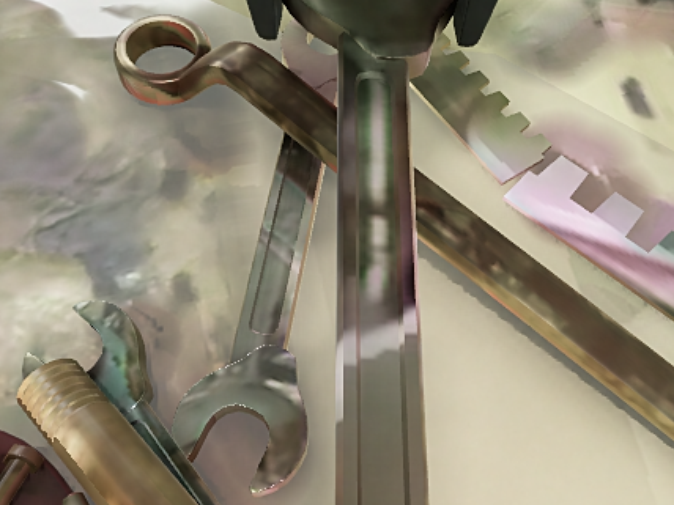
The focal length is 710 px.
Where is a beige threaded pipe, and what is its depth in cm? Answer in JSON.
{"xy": [122, 483], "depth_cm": 15.0}
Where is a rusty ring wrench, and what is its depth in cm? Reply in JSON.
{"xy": [482, 257], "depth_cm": 18.2}
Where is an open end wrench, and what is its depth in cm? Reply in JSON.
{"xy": [276, 268], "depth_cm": 19.4}
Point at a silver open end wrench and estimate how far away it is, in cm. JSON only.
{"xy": [377, 364], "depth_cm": 9.7}
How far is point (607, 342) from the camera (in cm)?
17.6
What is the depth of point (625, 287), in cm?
19.6
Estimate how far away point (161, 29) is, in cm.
22.4
